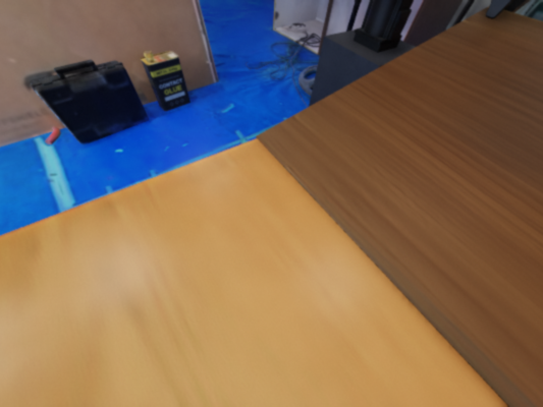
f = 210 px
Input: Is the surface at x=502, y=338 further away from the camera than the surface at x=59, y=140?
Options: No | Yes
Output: No
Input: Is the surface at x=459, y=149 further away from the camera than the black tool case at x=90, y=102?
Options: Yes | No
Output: No
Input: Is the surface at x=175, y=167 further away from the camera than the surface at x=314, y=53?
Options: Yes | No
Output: No
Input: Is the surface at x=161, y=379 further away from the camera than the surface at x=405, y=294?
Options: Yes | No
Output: No
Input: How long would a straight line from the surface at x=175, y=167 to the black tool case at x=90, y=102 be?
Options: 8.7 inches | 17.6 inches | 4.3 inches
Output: 17.6 inches
